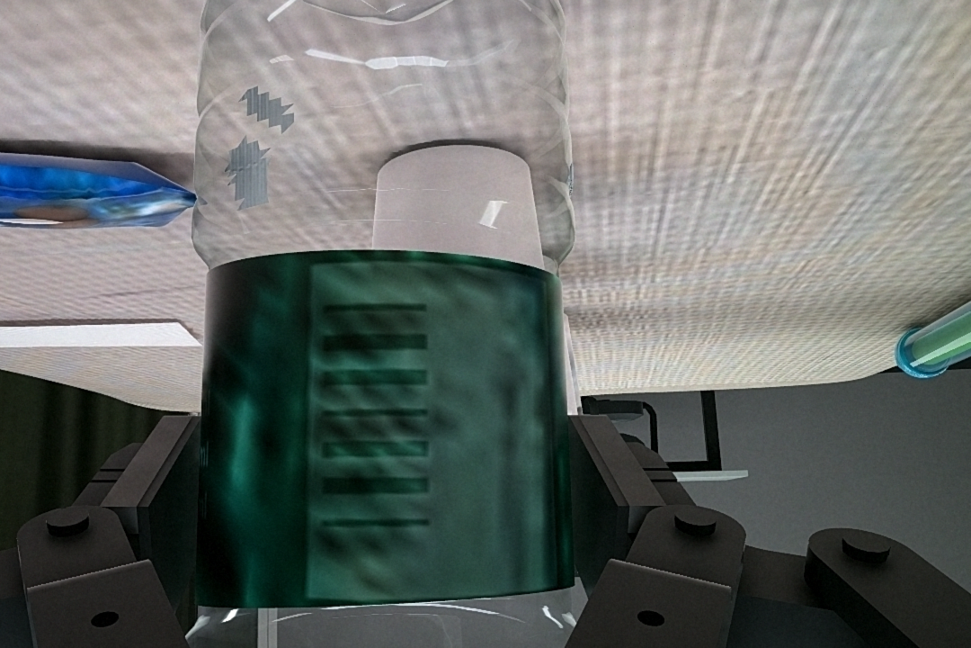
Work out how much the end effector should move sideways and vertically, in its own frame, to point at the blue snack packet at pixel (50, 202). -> 10.3 cm left; 3.2 cm up
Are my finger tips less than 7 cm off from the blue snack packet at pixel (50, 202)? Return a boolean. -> false
